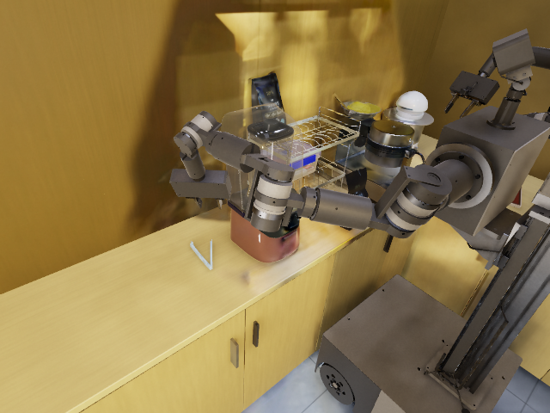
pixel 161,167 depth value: 3.9 feet.
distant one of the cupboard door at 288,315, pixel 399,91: Pixel 399,91.
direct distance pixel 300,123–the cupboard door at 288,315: 2.5 feet.
